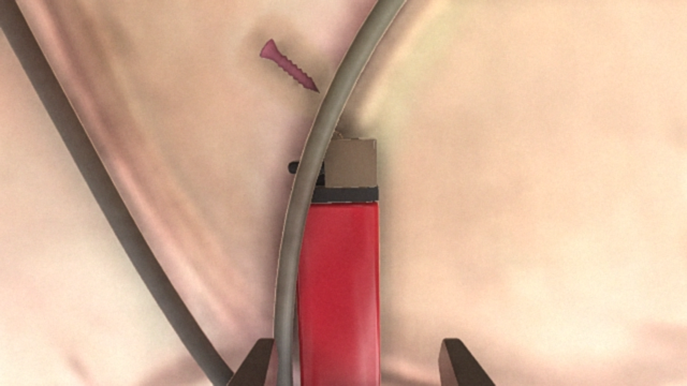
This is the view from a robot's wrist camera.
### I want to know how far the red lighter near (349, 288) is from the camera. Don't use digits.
four inches

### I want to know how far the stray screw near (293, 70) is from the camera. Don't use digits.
four inches

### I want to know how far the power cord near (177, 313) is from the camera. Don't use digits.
four inches

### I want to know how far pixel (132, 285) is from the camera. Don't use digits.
five inches

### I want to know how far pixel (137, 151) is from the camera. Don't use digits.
four inches

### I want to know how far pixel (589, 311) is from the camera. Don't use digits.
five inches

